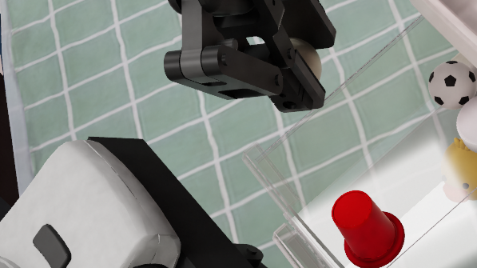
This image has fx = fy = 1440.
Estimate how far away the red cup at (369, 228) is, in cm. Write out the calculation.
True size ≈ 3.9 cm
Edges: (355, 190), (384, 265)
Apparent size = √((384 - 355)² + (265 - 190)²) = 80 px
Distance = focal length · true size / apparent size = 1440 · 3.9 / 80 = 70.2 cm
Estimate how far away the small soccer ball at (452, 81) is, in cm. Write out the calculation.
True size ≈ 2.4 cm
Edges: (452, 61), (452, 109)
Apparent size = 109 - 61 = 48 px
Distance = focal length · true size / apparent size = 1440 · 2.4 / 48 = 72.0 cm
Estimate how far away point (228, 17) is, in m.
0.614
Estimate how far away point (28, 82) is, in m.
1.053
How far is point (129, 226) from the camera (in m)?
0.487
